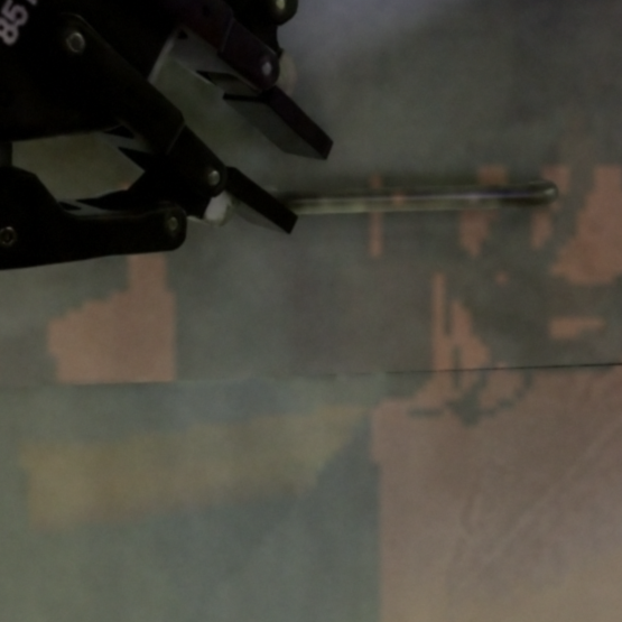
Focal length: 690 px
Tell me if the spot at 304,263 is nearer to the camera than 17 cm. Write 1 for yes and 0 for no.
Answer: 0
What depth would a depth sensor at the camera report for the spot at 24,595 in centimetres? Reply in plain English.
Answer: Its depth is about 32.1 cm.
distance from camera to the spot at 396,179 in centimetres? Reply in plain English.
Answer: About 26.8 cm.
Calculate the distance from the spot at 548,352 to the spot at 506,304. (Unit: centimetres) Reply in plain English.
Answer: Just about 2.8 cm.
